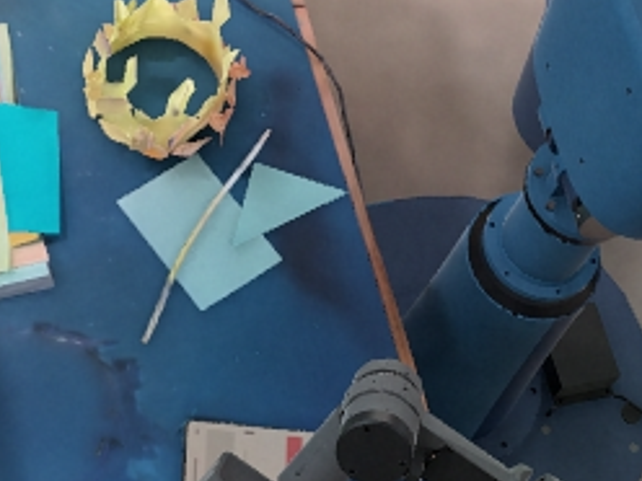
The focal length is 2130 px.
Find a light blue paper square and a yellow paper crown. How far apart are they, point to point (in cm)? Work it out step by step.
Light blue paper square: at (174, 205), depth ≈ 222.2 cm
Yellow paper crown: at (154, 146), depth ≈ 222.5 cm
Offset in the image plane ≈ 6.6 cm
Depth offset = 222.5 - 222.2 = 0.3 cm
Distance = √(offset in the image plane² + depth offset²) = √(6.6² + 0.3²) = 6.6 cm
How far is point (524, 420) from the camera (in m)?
2.72
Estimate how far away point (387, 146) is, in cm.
320.4
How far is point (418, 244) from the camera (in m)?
2.81
